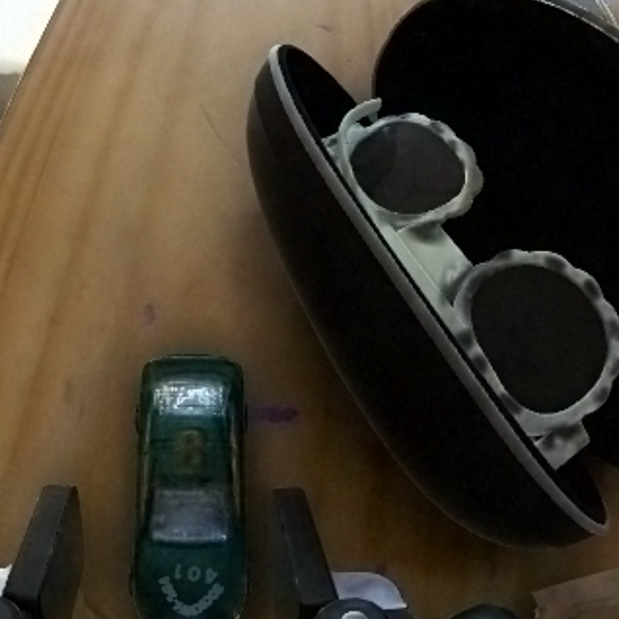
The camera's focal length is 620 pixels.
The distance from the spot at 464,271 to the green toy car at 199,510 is 0.086 meters.
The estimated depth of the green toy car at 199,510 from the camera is 0.132 meters.
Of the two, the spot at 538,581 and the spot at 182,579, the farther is the spot at 538,581.
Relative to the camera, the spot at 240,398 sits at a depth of 0.152 meters.
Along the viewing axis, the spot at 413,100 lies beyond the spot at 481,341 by 0.068 meters.
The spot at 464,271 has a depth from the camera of 0.156 meters.
